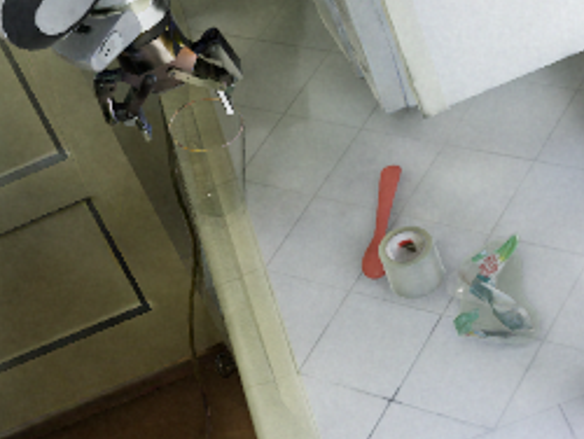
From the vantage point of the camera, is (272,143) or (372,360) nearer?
(372,360)

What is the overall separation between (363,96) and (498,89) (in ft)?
0.521

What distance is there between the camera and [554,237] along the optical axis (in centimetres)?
160.7

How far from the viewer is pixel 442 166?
172.5 cm

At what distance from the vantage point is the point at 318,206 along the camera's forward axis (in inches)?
68.55

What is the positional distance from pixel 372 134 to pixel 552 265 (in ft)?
0.993

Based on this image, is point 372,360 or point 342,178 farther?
point 342,178

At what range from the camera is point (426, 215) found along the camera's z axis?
168.2 centimetres

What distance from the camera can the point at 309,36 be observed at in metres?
1.951

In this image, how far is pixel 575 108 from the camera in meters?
1.724

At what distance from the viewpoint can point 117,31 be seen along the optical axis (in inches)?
60.97

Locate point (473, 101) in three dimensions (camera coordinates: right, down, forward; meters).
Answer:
(0.200, -0.131, 1.782)

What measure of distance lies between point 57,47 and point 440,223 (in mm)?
434

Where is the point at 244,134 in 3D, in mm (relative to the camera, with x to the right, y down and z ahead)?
(-56, -99, 1862)

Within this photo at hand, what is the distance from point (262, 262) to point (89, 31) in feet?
1.063

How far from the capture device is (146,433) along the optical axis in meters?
2.810
